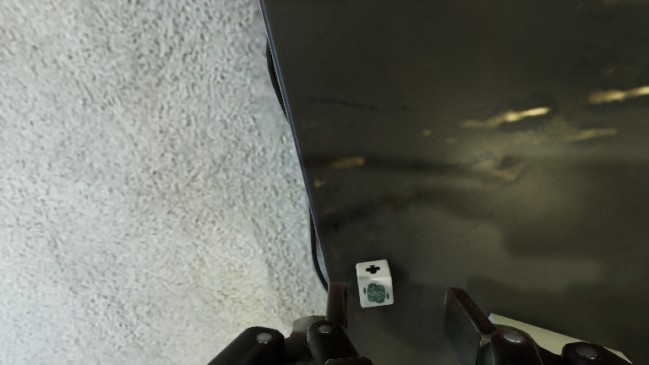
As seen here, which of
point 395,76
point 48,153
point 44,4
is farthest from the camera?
point 48,153

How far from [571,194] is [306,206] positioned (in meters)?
0.475

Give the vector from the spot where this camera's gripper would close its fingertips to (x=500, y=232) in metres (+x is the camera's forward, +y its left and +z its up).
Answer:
(0.016, -0.054, 0.029)

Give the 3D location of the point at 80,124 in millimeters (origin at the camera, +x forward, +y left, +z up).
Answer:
(580, 381, 91)

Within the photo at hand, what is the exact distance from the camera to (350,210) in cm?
17.7

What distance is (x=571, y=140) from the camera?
160mm

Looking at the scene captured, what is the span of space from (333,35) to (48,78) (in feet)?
1.940

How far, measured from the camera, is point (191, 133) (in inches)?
22.84

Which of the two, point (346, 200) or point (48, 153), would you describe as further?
point (48, 153)

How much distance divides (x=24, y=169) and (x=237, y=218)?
0.357 m

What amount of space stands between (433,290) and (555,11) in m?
0.135

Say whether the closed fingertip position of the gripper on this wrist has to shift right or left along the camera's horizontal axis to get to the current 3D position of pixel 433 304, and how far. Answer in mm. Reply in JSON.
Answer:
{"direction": "right", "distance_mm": 27}

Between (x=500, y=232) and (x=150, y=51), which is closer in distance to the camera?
(x=500, y=232)

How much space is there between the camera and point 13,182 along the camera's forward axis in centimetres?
61.9

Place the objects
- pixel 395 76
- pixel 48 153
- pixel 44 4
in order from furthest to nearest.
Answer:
pixel 48 153 → pixel 44 4 → pixel 395 76

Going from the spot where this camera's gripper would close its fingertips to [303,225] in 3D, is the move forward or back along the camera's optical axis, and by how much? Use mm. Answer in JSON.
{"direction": "forward", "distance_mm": 471}

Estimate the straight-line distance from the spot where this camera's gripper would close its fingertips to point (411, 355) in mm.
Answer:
67

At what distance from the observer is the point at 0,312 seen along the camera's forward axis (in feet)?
2.355

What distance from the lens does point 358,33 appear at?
0.486 ft

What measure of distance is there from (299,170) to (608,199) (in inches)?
18.19

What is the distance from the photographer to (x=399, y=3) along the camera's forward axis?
0.144 metres

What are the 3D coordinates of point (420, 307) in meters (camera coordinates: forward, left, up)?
(0.196, -0.051, -0.066)

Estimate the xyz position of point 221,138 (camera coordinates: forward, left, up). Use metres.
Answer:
(0.582, 0.161, 0.070)

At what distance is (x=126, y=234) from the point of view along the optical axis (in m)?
0.647

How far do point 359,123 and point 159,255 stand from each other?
0.608m

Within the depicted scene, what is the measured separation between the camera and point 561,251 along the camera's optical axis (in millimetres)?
180

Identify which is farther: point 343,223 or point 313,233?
point 313,233
